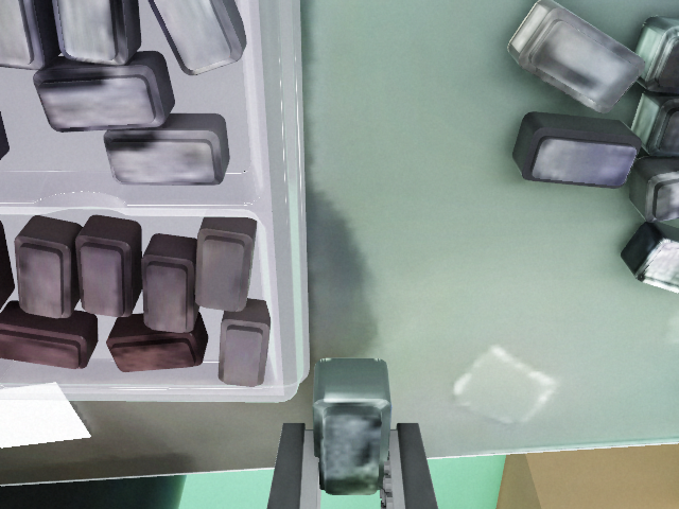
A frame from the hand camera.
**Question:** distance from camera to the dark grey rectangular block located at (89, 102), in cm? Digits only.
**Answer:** 13.0

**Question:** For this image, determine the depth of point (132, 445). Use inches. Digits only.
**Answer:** 8.9

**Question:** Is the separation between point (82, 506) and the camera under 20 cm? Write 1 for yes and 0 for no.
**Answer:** 0

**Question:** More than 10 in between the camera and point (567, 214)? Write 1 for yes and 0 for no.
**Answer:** 0

